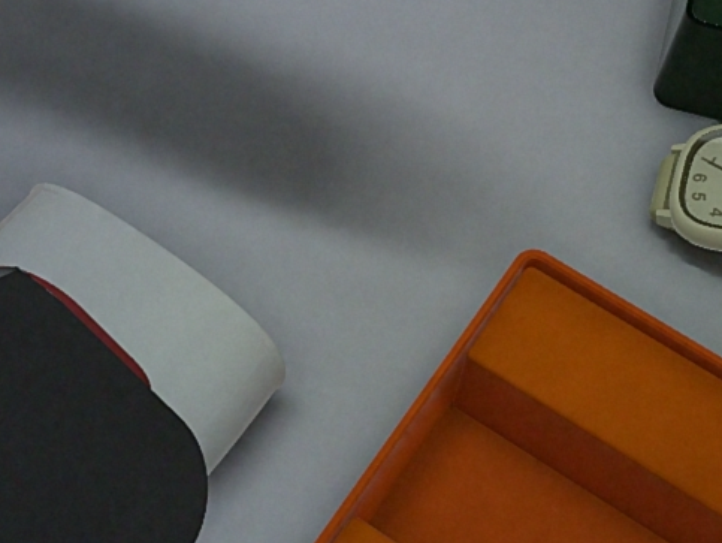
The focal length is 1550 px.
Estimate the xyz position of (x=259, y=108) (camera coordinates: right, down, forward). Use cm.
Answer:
(-2.6, -4.2, 39.8)

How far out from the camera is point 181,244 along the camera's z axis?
0.38 m

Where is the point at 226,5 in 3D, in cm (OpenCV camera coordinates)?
(-3.6, -7.1, 41.2)

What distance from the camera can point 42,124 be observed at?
392 mm

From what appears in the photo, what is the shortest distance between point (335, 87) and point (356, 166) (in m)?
0.02

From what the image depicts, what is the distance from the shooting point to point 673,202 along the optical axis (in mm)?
375

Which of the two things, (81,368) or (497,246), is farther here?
(497,246)

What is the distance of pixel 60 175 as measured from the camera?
385mm

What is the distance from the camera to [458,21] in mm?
414

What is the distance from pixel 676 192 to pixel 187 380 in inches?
5.18

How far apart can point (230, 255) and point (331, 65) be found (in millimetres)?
62

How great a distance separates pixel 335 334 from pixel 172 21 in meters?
0.10

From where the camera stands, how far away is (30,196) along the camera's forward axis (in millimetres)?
345

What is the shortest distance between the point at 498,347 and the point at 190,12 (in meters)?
0.14

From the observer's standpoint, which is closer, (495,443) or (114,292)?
(114,292)

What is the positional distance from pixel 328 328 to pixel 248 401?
4.5 centimetres

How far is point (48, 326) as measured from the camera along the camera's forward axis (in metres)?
0.20

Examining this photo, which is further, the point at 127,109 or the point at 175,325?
the point at 127,109

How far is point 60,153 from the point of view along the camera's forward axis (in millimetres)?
388

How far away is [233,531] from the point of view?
34.7cm

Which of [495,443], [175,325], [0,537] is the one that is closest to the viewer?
[0,537]

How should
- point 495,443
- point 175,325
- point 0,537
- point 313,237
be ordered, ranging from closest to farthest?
point 0,537
point 175,325
point 495,443
point 313,237

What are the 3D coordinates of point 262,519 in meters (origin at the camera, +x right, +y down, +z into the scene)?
(-0.022, 0.055, 0.348)
